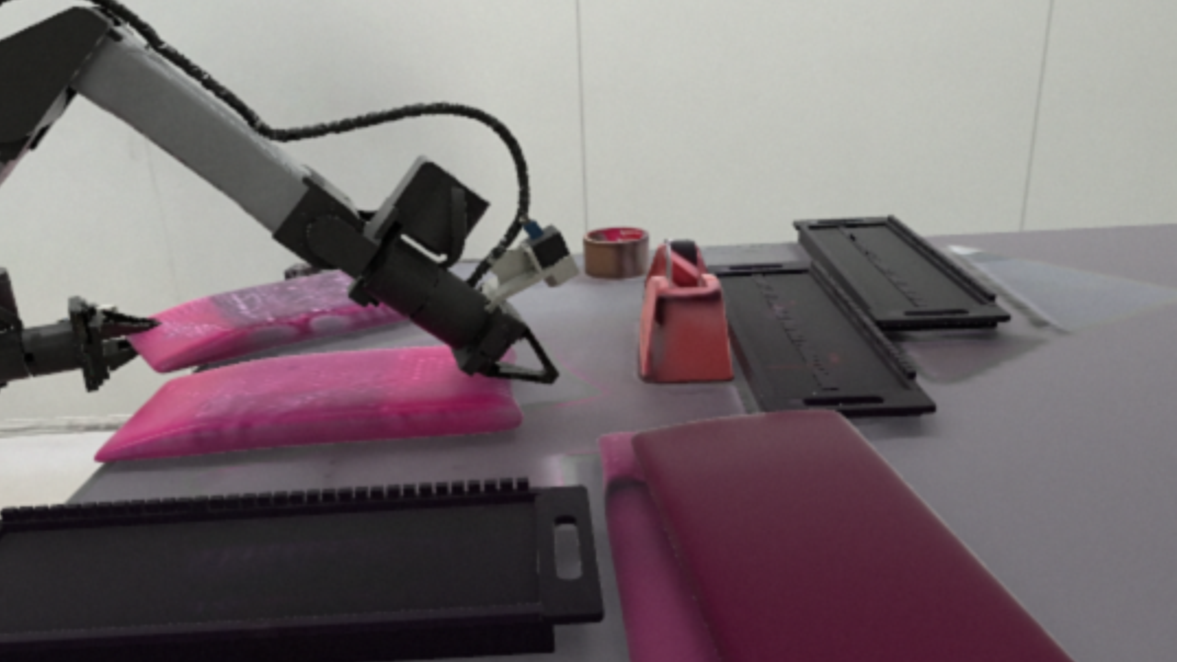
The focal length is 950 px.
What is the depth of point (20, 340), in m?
1.08
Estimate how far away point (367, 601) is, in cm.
58.5
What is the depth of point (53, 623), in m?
0.58
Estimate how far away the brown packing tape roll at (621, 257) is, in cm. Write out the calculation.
True size ≈ 8.7 cm
Edge pixels: (583, 254), (648, 254)
Apparent size = 648 − 583 = 65 px
Depth = focal length × true size / apparent size = 950 × 8.7 / 65 = 127.2 cm
